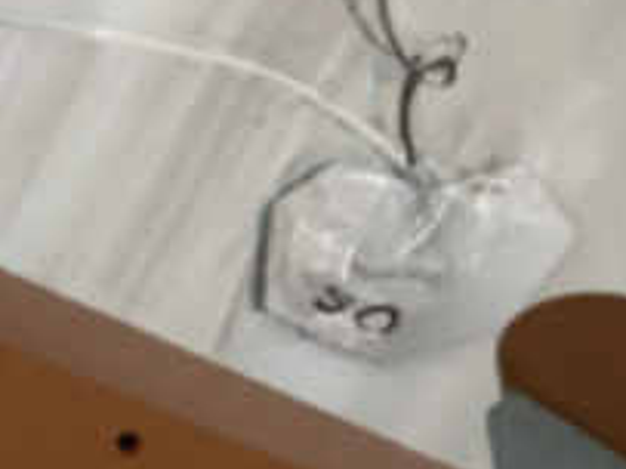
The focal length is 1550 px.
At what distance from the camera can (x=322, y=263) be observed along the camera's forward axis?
104.2cm

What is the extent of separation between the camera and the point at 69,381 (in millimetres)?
668

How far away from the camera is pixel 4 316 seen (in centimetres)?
69.8

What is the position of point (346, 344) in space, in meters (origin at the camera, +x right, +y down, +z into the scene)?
(0.022, 0.074, 1.073)

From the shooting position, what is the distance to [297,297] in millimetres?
1043

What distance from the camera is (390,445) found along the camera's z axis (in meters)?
0.924

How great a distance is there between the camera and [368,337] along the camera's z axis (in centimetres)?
107.7

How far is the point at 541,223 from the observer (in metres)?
1.114

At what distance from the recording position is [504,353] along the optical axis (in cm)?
14.8

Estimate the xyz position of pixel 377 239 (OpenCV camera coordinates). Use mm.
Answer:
(42, 3, 1050)

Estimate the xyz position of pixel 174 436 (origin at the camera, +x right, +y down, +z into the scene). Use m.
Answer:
(-0.062, 0.091, 0.699)

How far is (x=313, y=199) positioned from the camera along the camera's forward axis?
1028mm
